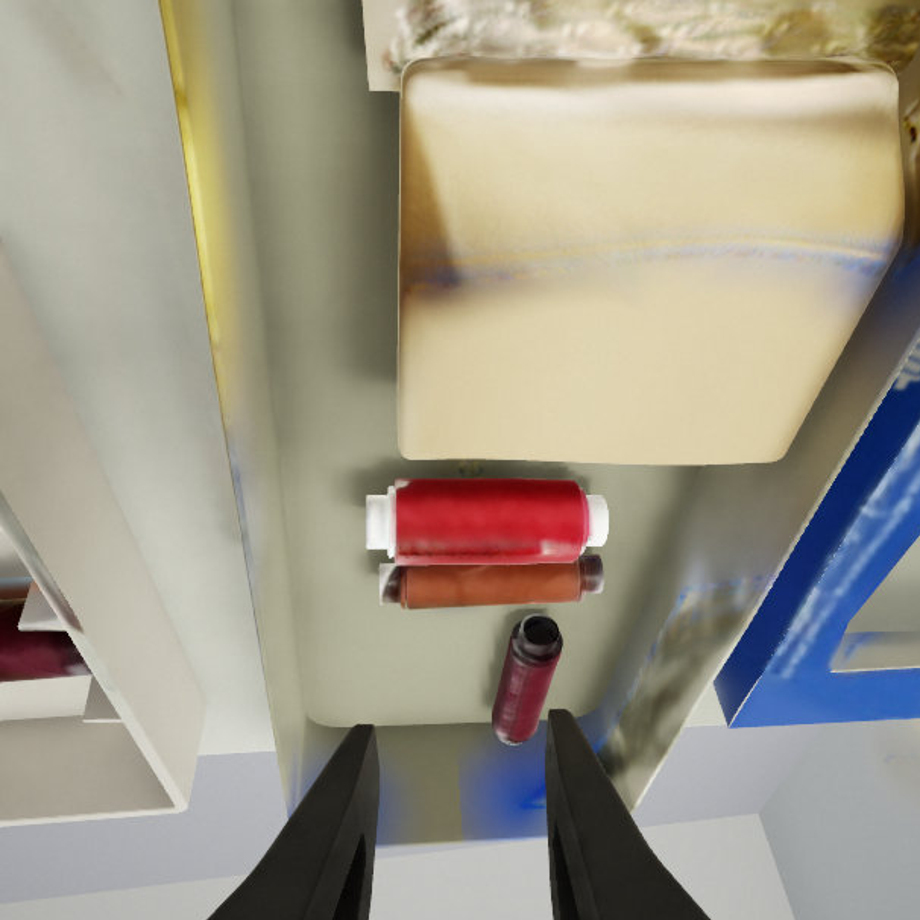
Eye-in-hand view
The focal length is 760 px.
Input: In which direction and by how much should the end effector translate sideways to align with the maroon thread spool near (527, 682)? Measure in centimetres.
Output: Around 1.7 centimetres to the right.
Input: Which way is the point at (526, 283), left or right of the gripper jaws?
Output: Easy: right.
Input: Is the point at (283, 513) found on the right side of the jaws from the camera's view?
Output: no
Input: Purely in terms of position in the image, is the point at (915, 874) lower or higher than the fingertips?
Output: The point at (915, 874) is lower in the image.
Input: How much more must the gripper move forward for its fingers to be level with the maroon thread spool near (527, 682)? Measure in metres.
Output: 0.087 metres or so.
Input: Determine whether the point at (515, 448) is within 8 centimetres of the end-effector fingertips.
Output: yes
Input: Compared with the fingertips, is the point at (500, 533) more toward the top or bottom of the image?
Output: The point at (500, 533) is nearer the top of the image than the fingertips.
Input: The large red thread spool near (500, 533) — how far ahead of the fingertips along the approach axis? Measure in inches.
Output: Around 2.6 inches to go.
